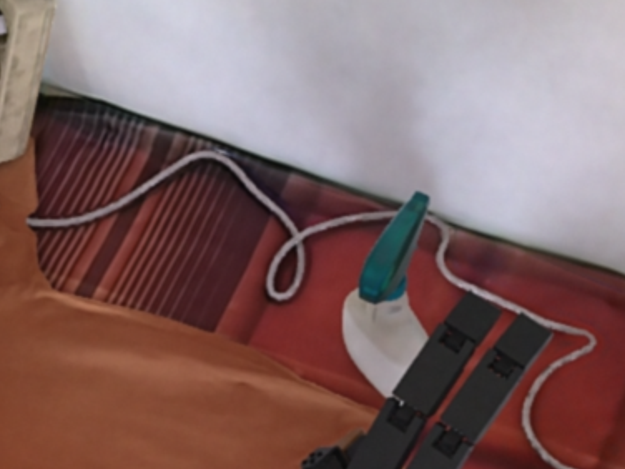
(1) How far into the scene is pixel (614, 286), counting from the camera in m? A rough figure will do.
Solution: 1.3
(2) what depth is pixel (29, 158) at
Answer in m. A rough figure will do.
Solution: 1.4
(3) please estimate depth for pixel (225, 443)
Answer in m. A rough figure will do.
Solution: 1.2
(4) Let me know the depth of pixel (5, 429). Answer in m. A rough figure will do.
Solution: 1.3
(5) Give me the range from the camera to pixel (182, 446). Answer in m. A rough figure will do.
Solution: 1.2
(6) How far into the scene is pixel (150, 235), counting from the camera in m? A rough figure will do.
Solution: 1.4
